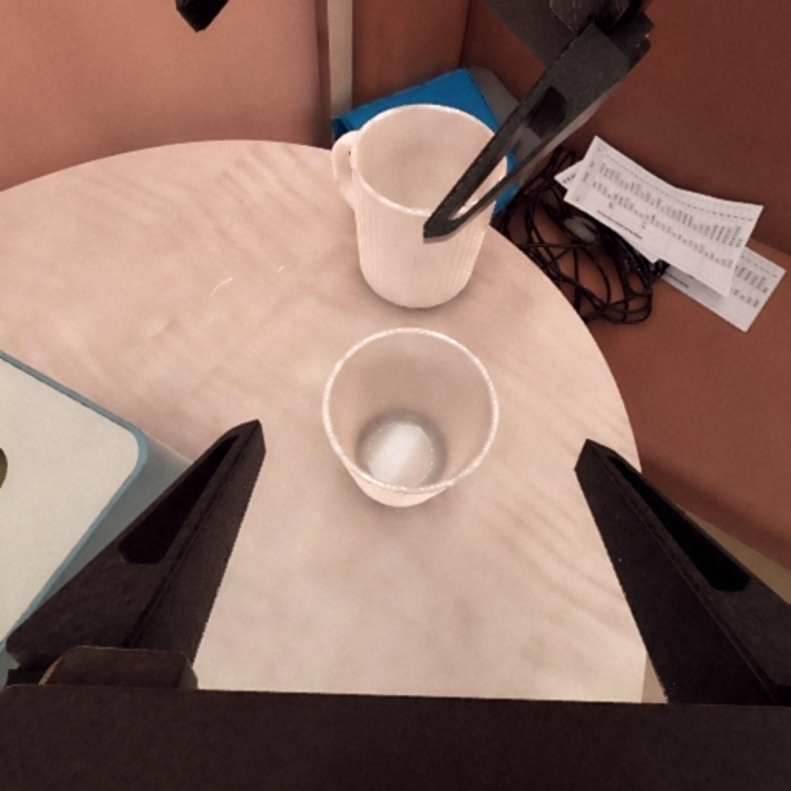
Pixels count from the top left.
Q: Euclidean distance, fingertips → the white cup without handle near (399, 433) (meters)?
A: 0.131 meters
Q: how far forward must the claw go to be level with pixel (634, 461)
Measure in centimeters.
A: 10.2 centimeters
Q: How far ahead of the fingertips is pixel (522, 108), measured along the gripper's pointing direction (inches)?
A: 1.7 inches
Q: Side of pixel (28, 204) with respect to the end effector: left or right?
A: Left
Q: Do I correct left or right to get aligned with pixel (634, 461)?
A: Right
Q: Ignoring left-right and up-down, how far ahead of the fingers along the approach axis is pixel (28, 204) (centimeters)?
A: 25.5 centimeters
